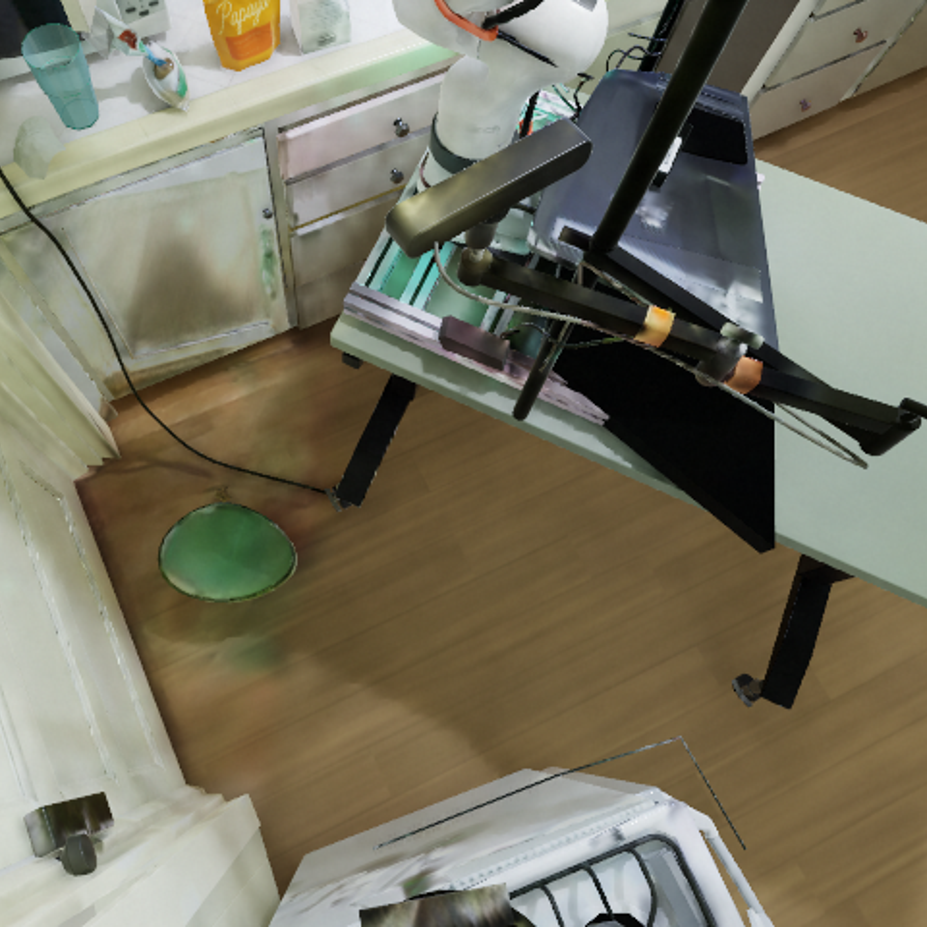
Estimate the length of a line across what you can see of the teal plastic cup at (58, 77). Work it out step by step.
Actual size ~ 7.9 cm
Edges: (38, 85), (88, 68)
Apparent size = sqrt((88 - 38)**2 + (85 - 68)**2) = 53 px
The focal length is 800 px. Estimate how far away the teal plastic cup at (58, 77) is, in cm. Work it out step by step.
Distance = focal length * actual size / apparent size = 800 * 7.9 / 53 = 119.2 cm
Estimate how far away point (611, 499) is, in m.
2.076
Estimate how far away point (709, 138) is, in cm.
107.9
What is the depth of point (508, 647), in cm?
195.9
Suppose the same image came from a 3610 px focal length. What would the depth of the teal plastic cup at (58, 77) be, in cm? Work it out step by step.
Distance = focal length * actual size / apparent size = 3610 * 7.9 / 53 = 538.1 cm
